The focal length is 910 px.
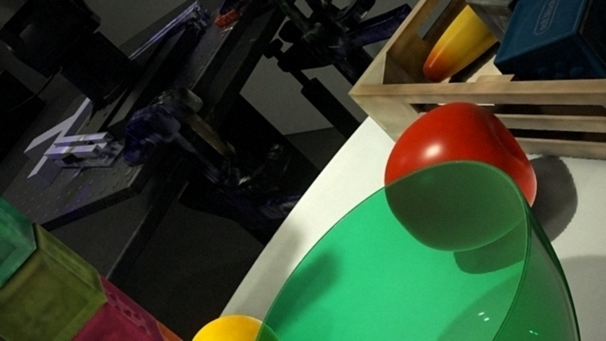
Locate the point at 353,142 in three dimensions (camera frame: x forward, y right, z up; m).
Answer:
(0.707, 0.039, 0.022)

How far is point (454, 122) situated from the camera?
0.461 m

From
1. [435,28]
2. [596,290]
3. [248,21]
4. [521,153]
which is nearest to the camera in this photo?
[596,290]

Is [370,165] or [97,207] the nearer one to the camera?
[370,165]

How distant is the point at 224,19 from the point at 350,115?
177 mm

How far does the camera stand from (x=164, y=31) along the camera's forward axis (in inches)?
40.95

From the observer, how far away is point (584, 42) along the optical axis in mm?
466

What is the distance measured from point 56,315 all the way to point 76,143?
0.464 metres

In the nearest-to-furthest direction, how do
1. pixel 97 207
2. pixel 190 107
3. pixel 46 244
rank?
pixel 46 244
pixel 190 107
pixel 97 207

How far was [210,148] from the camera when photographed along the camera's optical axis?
966 mm

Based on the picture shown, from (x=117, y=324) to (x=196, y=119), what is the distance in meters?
0.290

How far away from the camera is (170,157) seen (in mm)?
832

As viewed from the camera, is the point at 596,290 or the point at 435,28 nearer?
the point at 596,290

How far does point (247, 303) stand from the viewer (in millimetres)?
653

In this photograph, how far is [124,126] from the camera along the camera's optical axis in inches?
36.75

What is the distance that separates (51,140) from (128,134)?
371mm

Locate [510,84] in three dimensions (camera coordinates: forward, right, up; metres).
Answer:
(0.485, 0.110, 0.046)

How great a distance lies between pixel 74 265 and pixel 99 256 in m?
0.230

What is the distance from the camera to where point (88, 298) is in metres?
0.537

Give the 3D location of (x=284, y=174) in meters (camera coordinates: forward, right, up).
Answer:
(0.987, -0.020, -0.005)

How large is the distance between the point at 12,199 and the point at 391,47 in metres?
0.680

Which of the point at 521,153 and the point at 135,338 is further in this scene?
the point at 135,338

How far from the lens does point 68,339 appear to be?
21.12 inches
